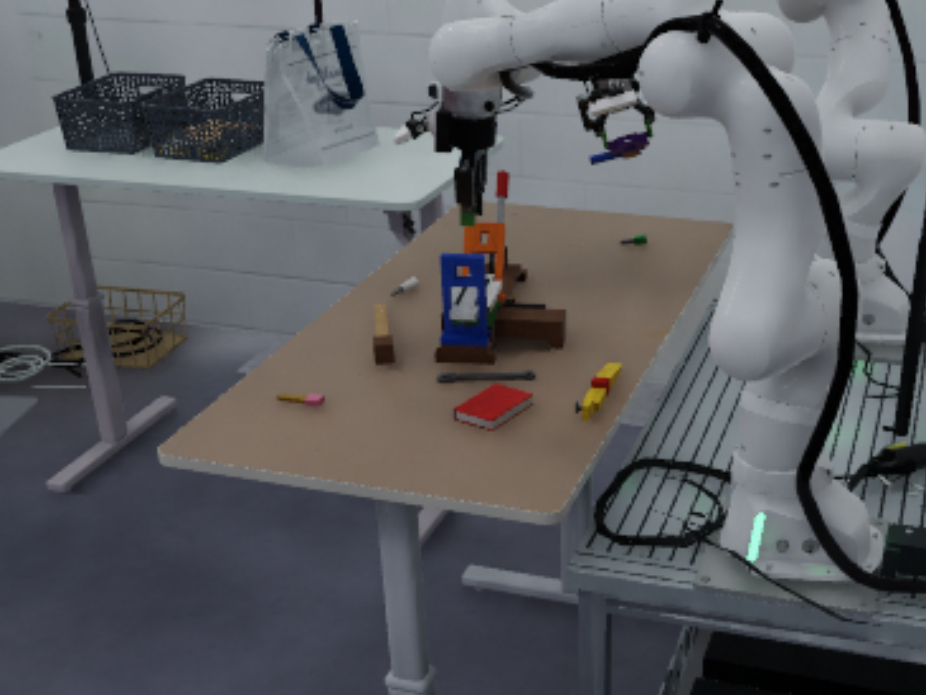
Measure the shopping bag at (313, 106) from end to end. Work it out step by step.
Physical size ~ 30.7 cm
Endpoints: (300, 28), (324, 164)
Size in the image = sqrt((324 - 300)**2 + (164 - 28)**2) = 138 px
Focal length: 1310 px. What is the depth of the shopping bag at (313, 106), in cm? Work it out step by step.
Distance = focal length * physical size / size in the image = 1310 * 30.7 / 138 = 291.4 cm
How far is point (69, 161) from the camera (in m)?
3.13
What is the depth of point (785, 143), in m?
1.53
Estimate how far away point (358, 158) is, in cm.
312.0
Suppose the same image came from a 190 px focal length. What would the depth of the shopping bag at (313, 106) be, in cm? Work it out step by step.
Distance = focal length * physical size / size in the image = 190 * 30.7 / 138 = 42.3 cm
